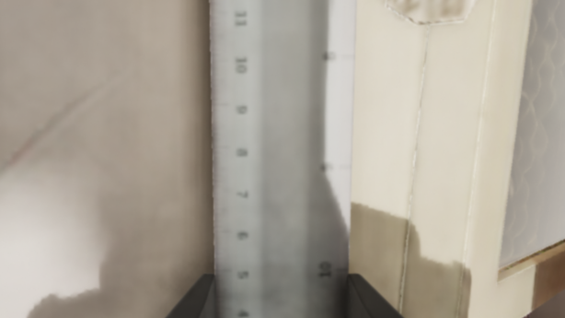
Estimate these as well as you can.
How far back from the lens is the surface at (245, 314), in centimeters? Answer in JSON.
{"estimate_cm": 11}
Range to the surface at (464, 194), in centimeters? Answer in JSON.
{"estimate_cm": 11}
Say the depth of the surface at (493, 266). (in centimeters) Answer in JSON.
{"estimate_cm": 13}
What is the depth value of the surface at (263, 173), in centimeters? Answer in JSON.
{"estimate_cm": 11}
